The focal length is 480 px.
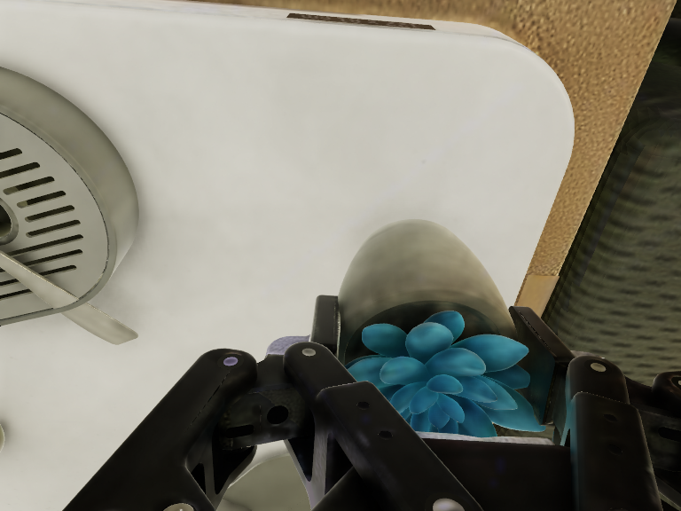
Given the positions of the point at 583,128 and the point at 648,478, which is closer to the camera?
the point at 648,478

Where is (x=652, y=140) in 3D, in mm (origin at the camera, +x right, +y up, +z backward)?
(180, 66, -275)

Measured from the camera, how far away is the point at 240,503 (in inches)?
14.31

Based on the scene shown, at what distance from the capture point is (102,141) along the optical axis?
19.2 centimetres

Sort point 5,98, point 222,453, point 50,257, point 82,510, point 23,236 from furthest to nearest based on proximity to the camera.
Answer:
point 50,257, point 23,236, point 5,98, point 222,453, point 82,510

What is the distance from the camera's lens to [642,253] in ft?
0.99

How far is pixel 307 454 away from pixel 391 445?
42mm

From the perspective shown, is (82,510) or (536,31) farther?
(536,31)

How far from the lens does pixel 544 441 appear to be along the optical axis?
9.6 centimetres

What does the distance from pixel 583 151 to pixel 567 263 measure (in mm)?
123

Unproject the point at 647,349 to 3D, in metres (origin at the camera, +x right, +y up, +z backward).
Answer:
(0.218, -0.066, -0.338)

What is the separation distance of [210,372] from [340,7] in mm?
162

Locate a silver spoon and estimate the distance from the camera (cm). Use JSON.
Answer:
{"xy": [101, 326], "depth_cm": 23.0}

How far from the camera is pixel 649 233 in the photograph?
0.967ft

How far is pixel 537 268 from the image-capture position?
0.921 ft

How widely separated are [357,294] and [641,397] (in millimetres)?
79

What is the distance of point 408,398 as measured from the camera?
0.13 metres

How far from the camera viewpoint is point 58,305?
0.22m
